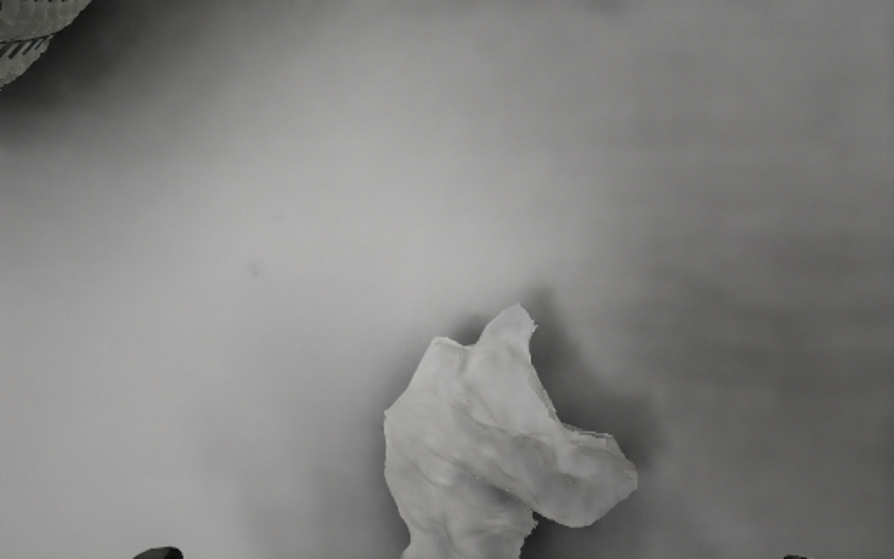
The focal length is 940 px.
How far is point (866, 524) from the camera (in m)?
0.168
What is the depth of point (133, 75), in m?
0.160
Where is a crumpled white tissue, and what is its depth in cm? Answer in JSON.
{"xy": [460, 458], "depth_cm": 14.8}
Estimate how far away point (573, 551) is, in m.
0.171
